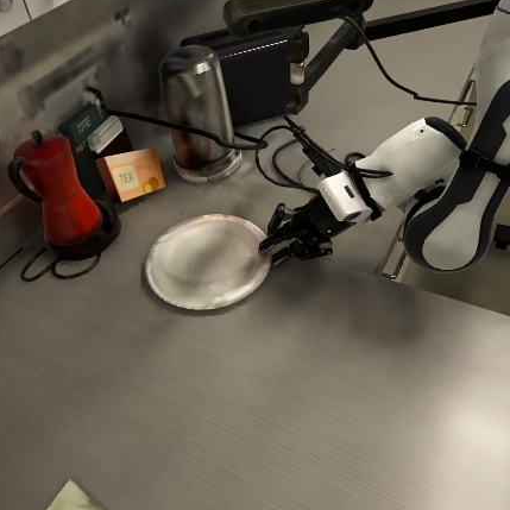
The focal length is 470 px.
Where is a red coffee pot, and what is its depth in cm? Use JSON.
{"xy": [52, 172], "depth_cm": 80.3}
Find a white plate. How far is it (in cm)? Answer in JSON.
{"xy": [206, 259], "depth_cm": 88.3}
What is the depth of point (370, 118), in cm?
115.6
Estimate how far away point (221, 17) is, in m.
1.37
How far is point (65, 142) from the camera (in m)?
0.82
